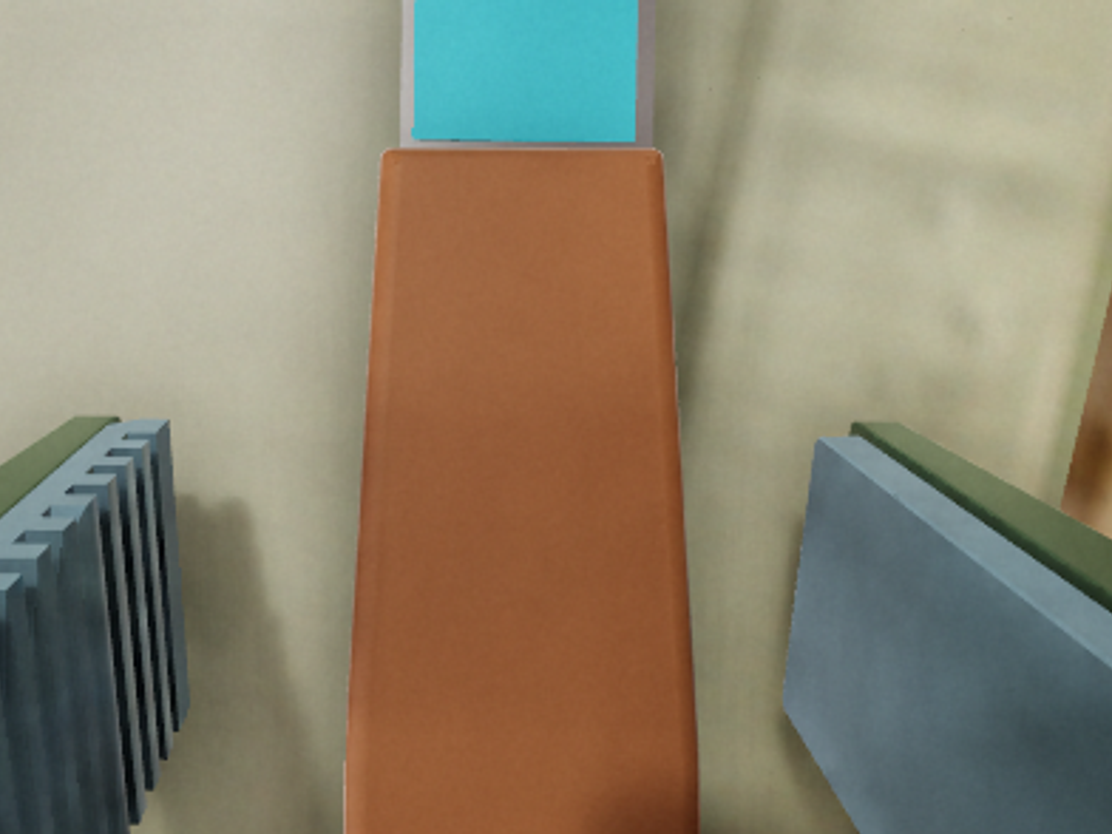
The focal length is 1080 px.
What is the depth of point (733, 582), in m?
0.095
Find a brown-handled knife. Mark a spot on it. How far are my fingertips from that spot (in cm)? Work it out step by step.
Where the fingertips would meet: at (482, 572), depth ≈ 8.3 cm
Brown-handled knife: at (483, 293), depth ≈ 8.5 cm
Ahead = object depth - fingertip depth = 8.5 - 8.3 = 0.2 cm
Right of the fingertips ≈ 0.0 cm
Down from the fingertips ≈ -2.2 cm
Total distance = √(ahead² + right² + down²) = √(0.2² + 0.0² + (-2.2)²) = 2.2 cm
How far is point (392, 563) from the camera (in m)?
0.086
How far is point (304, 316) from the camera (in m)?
0.095
